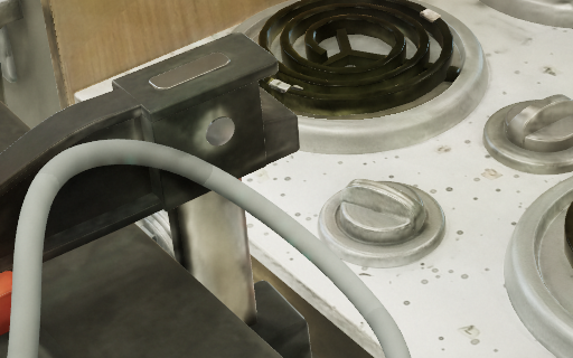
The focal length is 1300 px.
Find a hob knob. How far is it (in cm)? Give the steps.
Position in the image: (546, 116)
Endpoints: (538, 99), (538, 152)
Size in pixels = 152 - 99 = 53 px
True size ≈ 2.4 cm
Distance from the camera = focal length × true size / size in pixels = 1300 × 2.4 / 53 = 58.9 cm
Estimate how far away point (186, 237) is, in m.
0.291
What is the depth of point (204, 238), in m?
0.294
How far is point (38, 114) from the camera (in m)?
0.702
